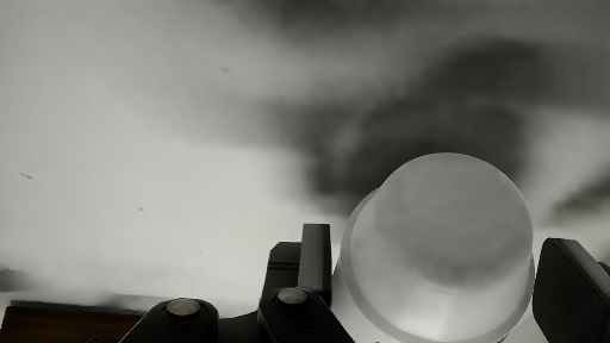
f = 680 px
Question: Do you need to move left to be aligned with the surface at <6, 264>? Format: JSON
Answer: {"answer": true}

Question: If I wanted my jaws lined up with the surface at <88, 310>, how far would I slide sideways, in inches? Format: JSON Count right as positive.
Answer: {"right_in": -4.6}

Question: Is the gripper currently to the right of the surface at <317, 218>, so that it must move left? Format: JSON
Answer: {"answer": true}

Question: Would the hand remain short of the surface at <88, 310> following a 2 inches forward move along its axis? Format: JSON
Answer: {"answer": true}

